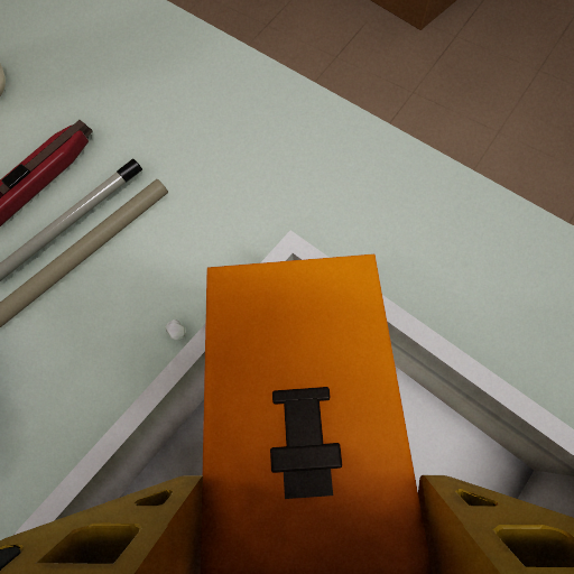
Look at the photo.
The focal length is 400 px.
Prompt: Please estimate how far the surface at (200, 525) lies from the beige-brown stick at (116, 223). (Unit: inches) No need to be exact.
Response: 8 inches

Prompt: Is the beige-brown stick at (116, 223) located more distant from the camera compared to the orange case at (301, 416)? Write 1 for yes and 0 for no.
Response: 1

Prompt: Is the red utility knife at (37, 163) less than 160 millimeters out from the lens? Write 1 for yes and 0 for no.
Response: 0

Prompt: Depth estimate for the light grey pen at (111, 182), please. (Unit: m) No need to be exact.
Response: 0.26 meters

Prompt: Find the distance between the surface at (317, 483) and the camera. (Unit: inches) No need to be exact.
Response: 3 inches

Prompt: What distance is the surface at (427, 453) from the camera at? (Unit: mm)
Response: 194 millimeters

